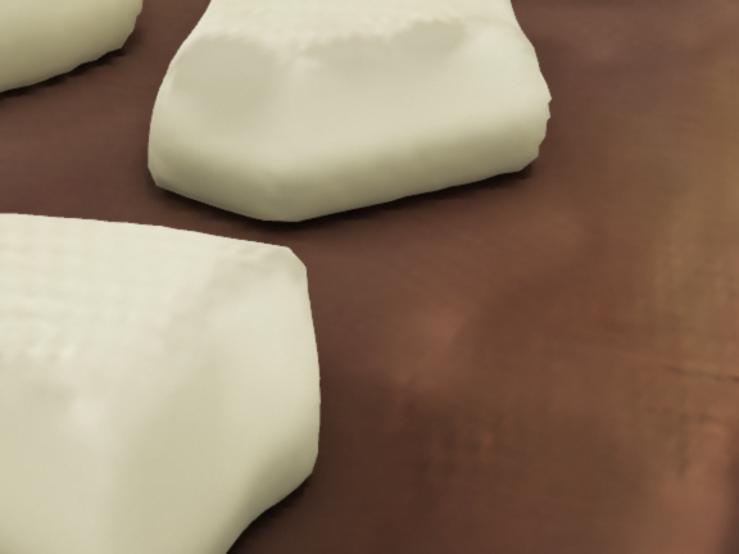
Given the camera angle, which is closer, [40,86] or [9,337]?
[9,337]

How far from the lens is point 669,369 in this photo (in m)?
0.297

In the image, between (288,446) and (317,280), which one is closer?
(288,446)

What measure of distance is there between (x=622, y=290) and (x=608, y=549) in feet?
0.207

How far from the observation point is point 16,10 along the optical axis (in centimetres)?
33.3

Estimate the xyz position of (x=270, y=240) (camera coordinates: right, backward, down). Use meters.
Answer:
(-0.018, -0.317, -0.007)

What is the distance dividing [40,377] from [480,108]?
116 mm

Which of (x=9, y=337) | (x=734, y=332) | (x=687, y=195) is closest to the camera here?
(x=9, y=337)

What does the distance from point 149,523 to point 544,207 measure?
0.127 metres

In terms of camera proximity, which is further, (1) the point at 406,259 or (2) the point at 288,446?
(1) the point at 406,259

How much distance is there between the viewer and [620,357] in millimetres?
298

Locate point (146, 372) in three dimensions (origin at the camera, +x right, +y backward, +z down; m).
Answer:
(-0.031, -0.236, 0.013)

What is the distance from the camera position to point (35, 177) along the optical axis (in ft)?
1.072

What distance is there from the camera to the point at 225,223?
0.320 meters

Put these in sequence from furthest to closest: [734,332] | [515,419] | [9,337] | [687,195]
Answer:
[687,195] > [734,332] > [515,419] > [9,337]

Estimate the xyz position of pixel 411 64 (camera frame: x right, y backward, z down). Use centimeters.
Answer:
(0.8, -31.5, -3.9)

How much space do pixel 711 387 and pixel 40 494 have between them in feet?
0.401

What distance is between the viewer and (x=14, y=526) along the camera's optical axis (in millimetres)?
229

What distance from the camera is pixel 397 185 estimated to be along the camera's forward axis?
0.321 metres

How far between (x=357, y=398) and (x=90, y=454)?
0.228 ft

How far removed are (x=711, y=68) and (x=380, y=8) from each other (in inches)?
3.40

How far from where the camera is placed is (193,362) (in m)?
0.241

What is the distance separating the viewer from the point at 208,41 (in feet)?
1.038
